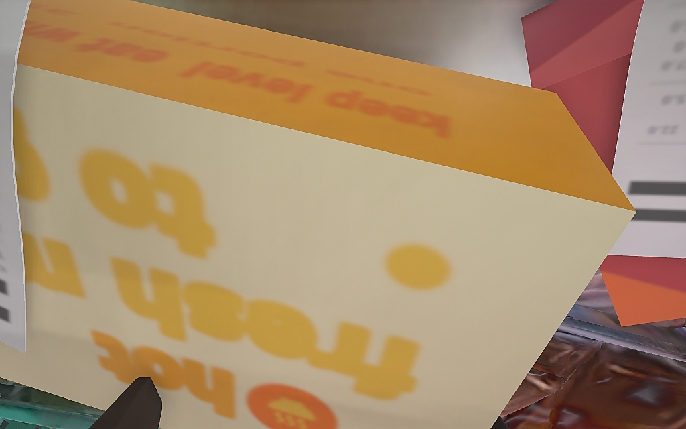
gripper has to go left to reach point 536,24?
(A) No
(B) Yes

(A)

What is the remaining forward travel for the fingers to reach point 536,24?
(A) 5.1 cm
(B) 2.8 cm
(C) 9.3 cm

(C)

how far ahead of the gripper tips is point 610,324 along its axis
(A) 12.5 cm
(B) 7.7 cm

(B)

Camera-to-point 37,371 range?
(A) 24.4 cm
(B) 12.9 cm
(C) 46.2 cm

(B)

So is point 610,324 left of the fingers, or right of them?
(A) left
(B) right

(B)

Camera view: point 37,371 left or right of the gripper?
(A) left
(B) right

(A)

